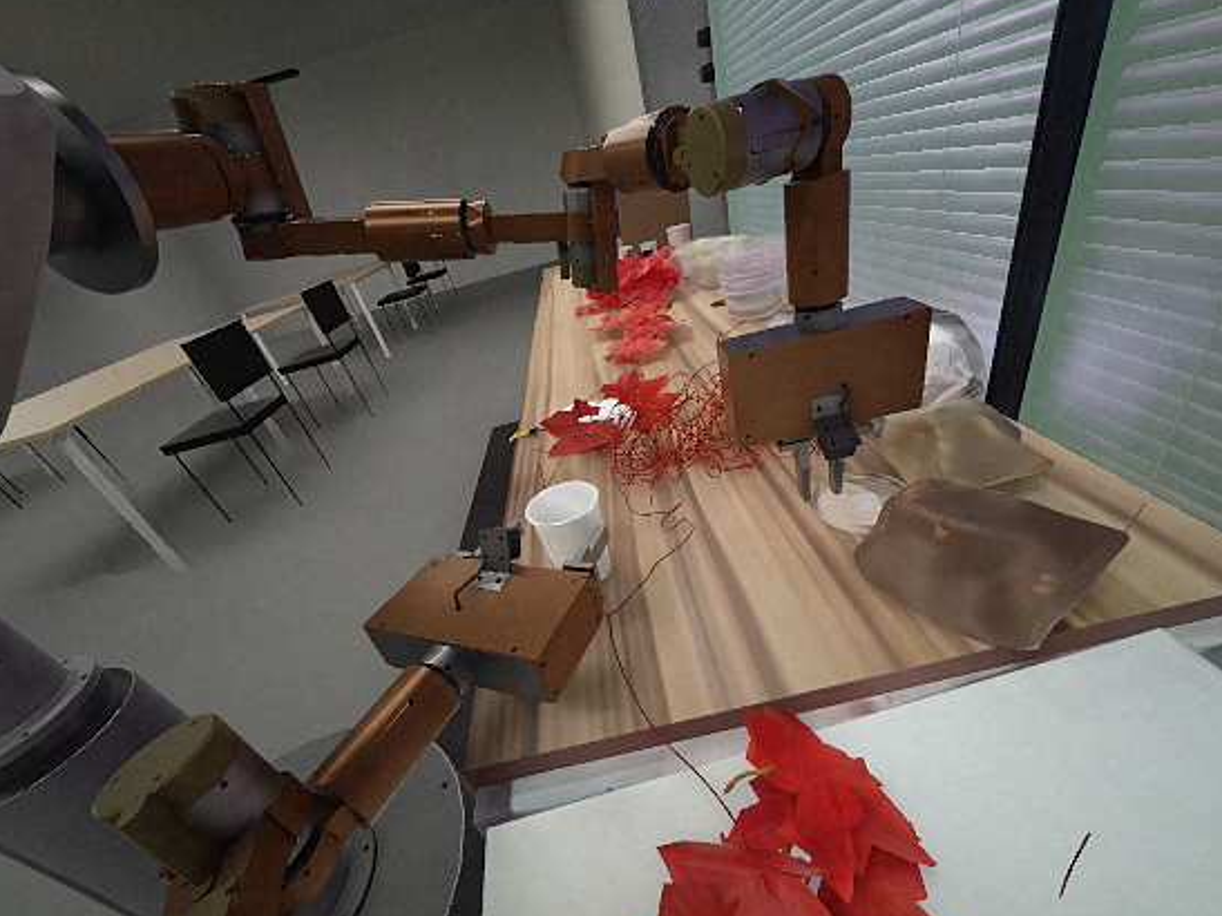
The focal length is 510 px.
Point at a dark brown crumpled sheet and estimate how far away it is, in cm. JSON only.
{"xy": [1030, 581], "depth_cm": 33.5}
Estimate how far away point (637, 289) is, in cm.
132.2
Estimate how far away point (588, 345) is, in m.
1.185
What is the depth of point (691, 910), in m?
0.243
